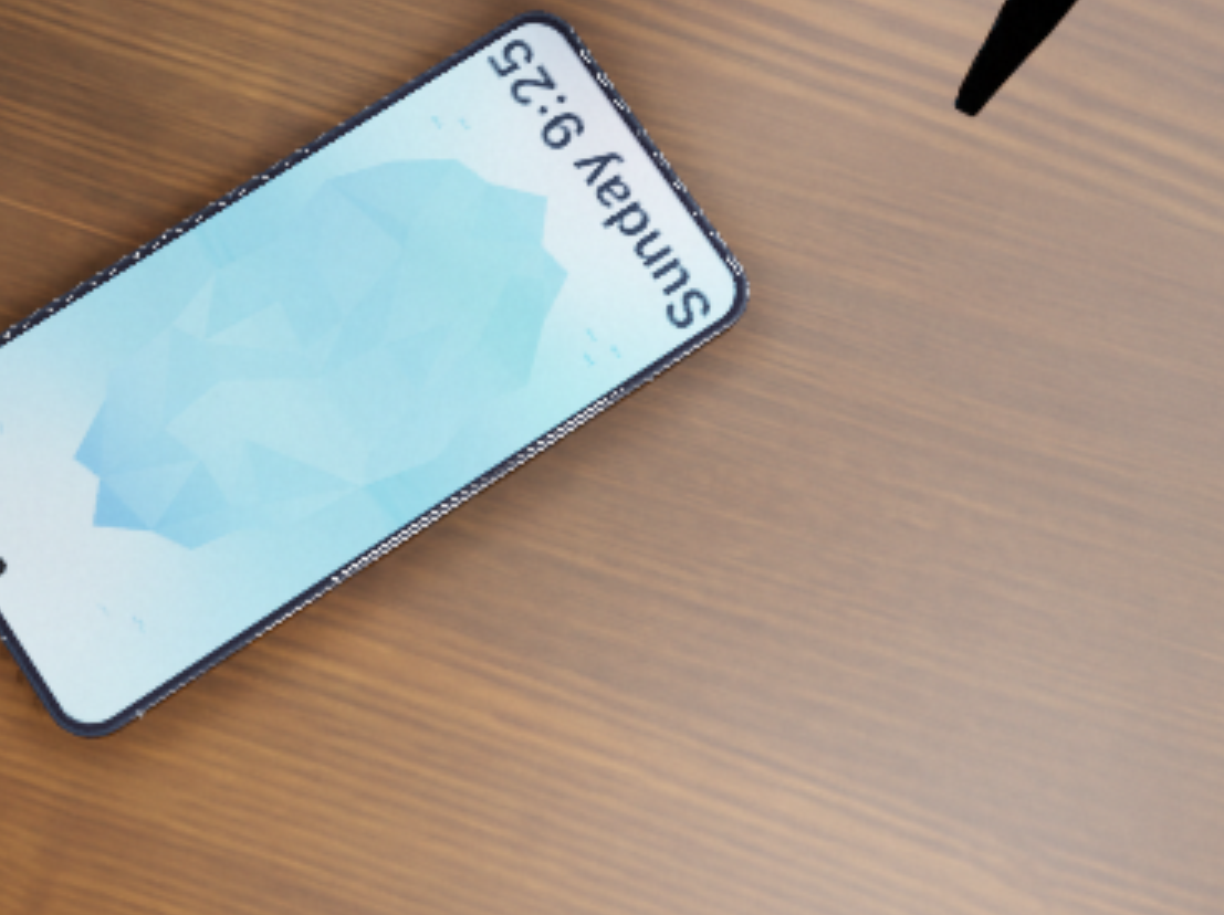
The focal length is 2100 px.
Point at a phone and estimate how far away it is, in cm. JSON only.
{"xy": [343, 412], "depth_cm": 37.3}
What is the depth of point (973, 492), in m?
0.382
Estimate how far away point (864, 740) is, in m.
0.371
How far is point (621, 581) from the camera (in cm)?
37.6
